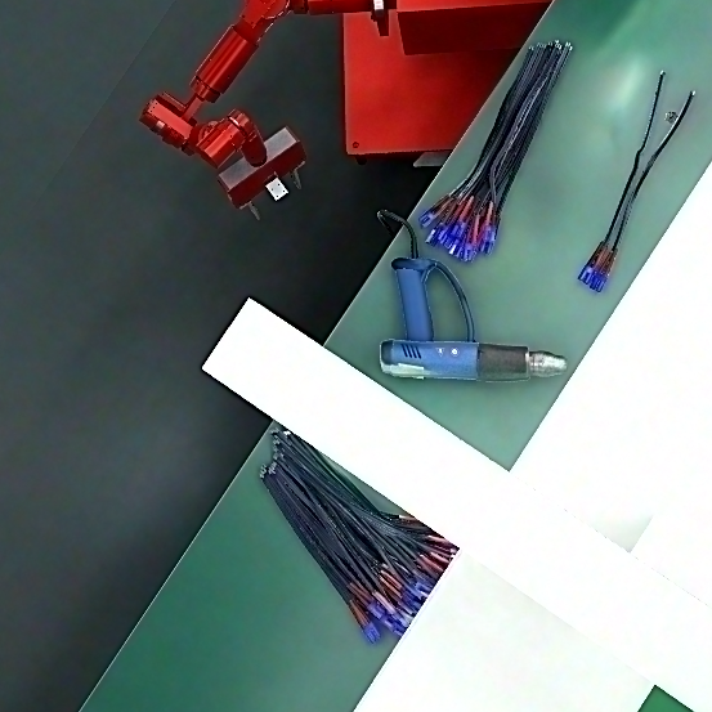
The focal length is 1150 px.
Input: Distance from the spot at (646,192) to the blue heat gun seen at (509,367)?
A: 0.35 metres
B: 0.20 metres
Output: A: 0.35 metres
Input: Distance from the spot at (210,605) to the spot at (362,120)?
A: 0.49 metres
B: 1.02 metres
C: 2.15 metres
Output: B: 1.02 metres
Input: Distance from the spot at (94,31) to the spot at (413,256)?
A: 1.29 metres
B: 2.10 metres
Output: A: 1.29 metres
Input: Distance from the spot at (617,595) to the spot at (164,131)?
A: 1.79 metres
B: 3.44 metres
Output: A: 1.79 metres
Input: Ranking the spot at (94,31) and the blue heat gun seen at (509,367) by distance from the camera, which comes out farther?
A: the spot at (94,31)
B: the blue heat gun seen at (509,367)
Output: A: the spot at (94,31)
